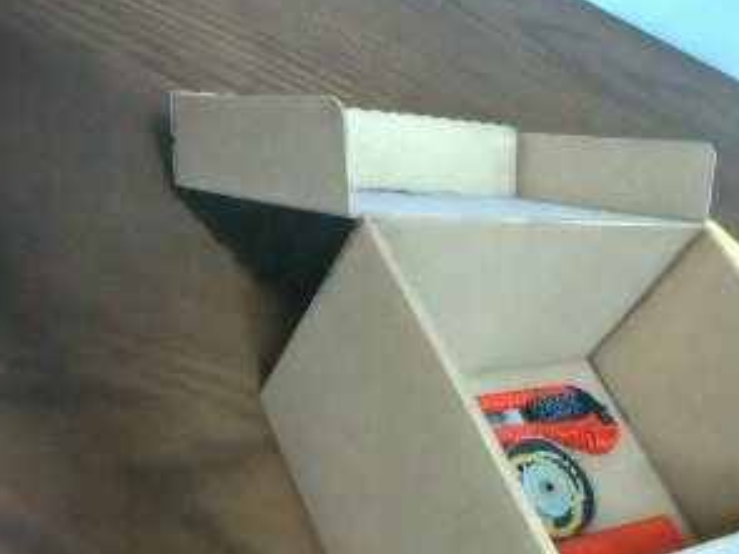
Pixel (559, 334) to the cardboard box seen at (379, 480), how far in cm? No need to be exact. roughly 16 cm
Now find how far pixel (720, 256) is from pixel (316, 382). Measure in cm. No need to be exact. roughly 19 cm
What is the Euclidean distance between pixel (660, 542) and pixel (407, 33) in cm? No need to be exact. roughly 38 cm
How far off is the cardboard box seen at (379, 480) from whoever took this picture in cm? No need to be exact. roughly 30 cm
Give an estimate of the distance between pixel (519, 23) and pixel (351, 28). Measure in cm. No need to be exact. roughly 18 cm
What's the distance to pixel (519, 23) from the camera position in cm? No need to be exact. roughly 72 cm
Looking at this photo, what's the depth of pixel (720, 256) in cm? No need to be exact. roughly 40 cm
